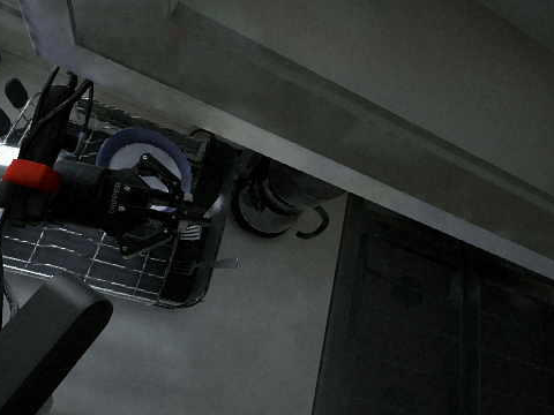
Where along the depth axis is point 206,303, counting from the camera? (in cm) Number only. 71.7
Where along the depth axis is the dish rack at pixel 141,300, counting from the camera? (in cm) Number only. 56.5
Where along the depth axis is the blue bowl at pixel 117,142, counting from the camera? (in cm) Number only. 64.0
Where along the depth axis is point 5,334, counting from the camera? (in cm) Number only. 18.0
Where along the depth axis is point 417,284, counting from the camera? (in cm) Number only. 90.0
